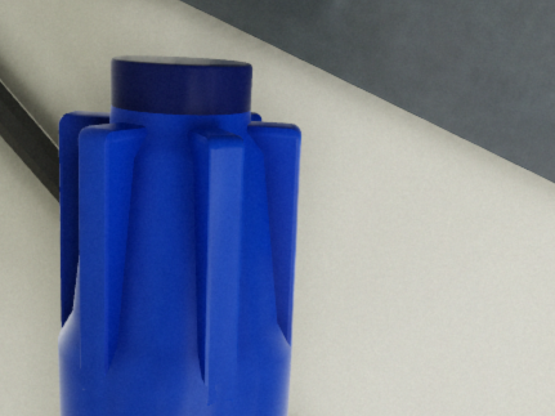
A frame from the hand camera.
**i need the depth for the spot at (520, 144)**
94 millimetres

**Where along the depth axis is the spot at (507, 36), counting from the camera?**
90 millimetres

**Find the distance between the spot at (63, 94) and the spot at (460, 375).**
69 millimetres

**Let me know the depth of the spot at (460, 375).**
109 millimetres

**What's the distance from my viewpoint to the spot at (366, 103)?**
95 millimetres

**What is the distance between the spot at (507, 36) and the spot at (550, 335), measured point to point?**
45 millimetres

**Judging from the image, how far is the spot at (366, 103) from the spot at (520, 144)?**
21 millimetres

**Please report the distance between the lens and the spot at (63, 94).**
92 millimetres

